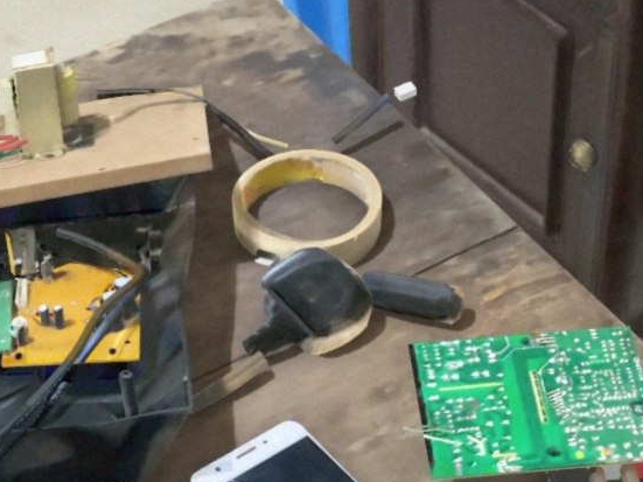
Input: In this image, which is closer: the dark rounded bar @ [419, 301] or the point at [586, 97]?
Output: the dark rounded bar @ [419, 301]
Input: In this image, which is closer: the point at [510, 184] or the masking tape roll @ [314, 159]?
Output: the masking tape roll @ [314, 159]
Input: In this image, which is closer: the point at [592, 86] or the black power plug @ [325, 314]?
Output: the black power plug @ [325, 314]
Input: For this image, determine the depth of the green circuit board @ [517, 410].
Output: about 104.3cm
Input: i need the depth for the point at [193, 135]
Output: about 116.7cm
